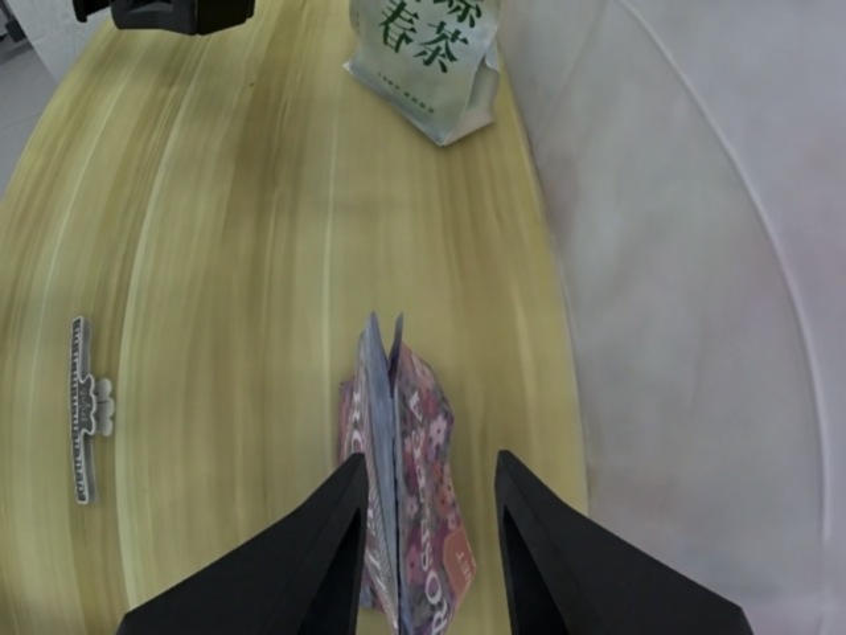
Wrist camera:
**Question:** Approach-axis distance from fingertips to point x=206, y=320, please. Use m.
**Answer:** 0.168 m more.

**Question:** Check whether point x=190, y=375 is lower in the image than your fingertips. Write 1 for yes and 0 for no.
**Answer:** 0.

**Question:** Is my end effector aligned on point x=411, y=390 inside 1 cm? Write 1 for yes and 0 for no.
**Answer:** 0

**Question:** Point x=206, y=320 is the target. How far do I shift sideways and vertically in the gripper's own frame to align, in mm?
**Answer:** Move 164 mm to the left and 30 mm down.

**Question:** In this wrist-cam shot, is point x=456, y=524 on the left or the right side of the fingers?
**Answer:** Easy: right.

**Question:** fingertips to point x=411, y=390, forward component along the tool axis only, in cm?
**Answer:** Something like 7.4 cm.

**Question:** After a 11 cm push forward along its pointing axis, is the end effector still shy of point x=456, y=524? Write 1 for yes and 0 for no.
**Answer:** 0

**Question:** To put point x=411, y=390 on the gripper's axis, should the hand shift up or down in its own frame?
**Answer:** It's down in the gripper's frame.

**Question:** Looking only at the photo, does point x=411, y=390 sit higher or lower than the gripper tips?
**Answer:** Point x=411, y=390 is higher in the photo.

